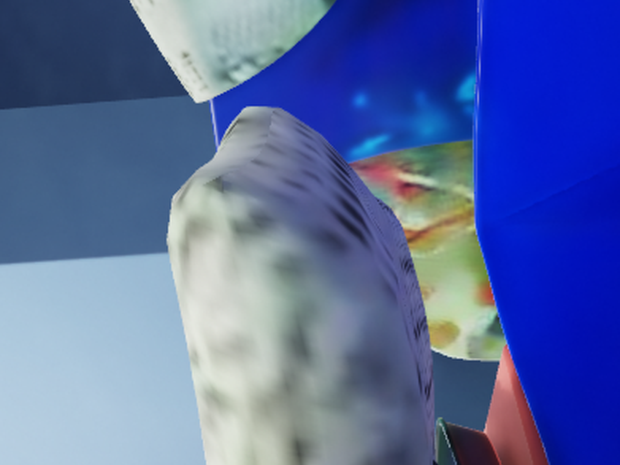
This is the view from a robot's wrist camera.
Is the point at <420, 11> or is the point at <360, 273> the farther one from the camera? The point at <420, 11>
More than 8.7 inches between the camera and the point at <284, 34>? Yes
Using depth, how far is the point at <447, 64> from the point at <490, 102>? 2.3 inches
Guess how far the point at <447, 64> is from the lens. 20.9 inches
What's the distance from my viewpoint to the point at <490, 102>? 19.7 inches
